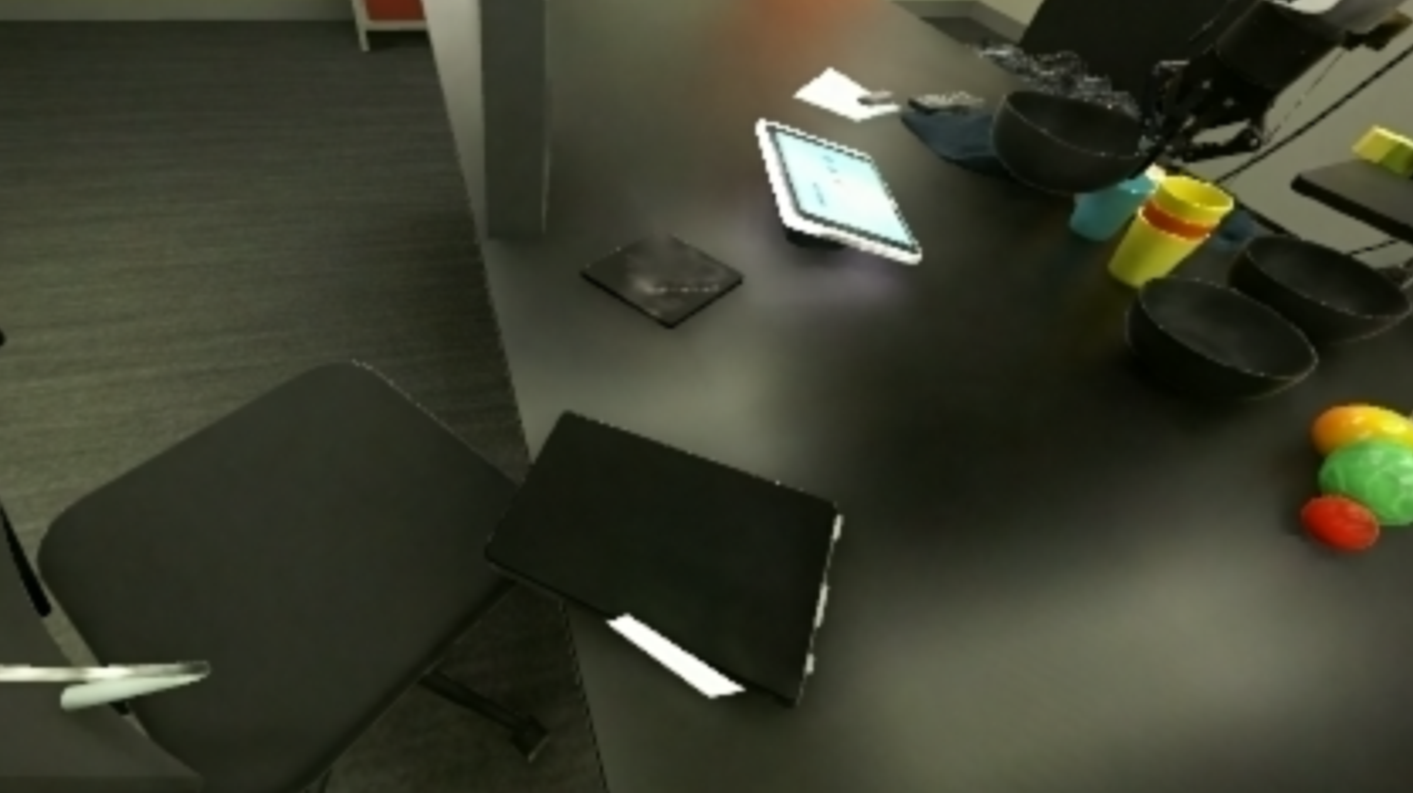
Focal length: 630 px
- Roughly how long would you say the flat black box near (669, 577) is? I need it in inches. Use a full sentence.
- At full length, the flat black box near (669, 577) measures close to 9.9 inches.
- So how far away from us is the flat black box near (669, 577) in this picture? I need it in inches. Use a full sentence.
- Along the camera's viewing axis, the flat black box near (669, 577) is 18.7 inches out.
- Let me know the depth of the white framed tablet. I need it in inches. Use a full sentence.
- From the viewpoint of this photo, the white framed tablet is 32.8 inches away.
